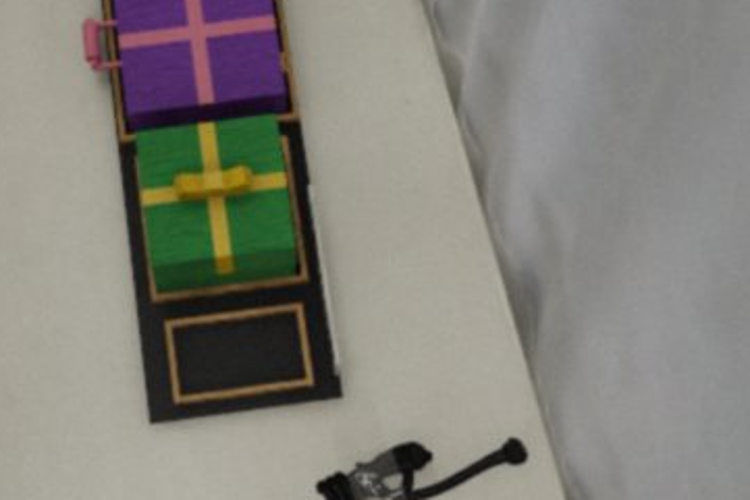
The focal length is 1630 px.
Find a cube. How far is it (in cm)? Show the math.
Location: (237, 202)
Endpoints: (205, 122), (225, 273)
Span in pixels = sqrt((225 - 205)^2 + (273 - 122)^2) = 152 px
True span: about 9.5 cm
Depth = focal length * true span / span in pixels = 1630 * 9.5 / 152 = 101.9 cm
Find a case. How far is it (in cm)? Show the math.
Location: (217, 57)
Endpoints: (85, 56), (276, 31)
Span in pixels = sqrt((276 - 85)^2 + (56 - 31)^2) = 193 px
True span: about 12.6 cm
Depth = focal length * true span / span in pixels = 1630 * 12.6 / 193 = 106.4 cm
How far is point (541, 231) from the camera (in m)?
0.977
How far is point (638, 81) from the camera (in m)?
0.728
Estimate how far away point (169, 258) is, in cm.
98.7
